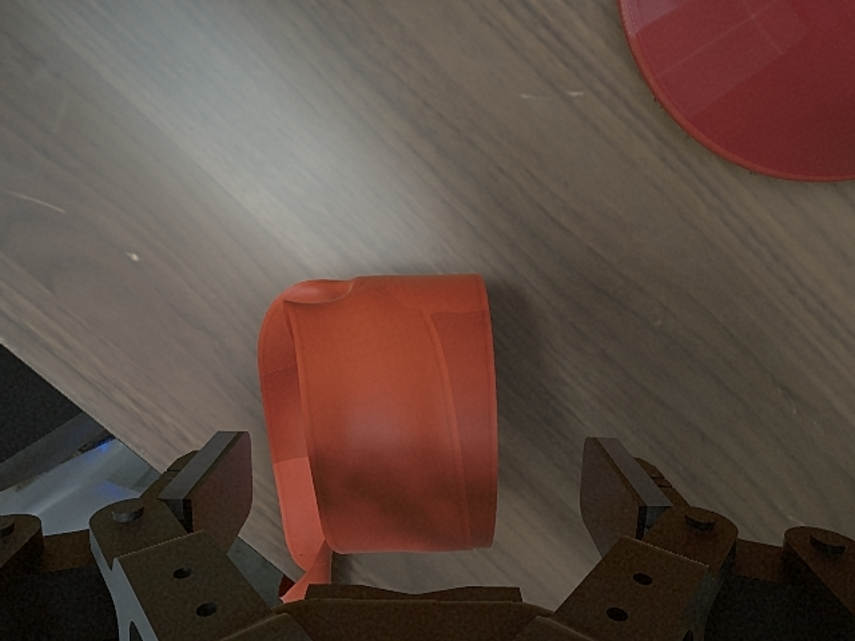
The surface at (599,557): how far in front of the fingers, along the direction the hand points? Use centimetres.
8.9 cm
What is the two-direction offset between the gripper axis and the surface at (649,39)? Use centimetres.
right: 8.0 cm, then up: 12.1 cm
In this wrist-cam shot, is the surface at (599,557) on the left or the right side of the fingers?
right
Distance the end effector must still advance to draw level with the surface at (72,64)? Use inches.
3.4 in
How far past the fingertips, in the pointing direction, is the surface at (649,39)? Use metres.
0.075 m
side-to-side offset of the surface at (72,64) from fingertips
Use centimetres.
left: 12.6 cm
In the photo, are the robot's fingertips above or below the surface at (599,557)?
above
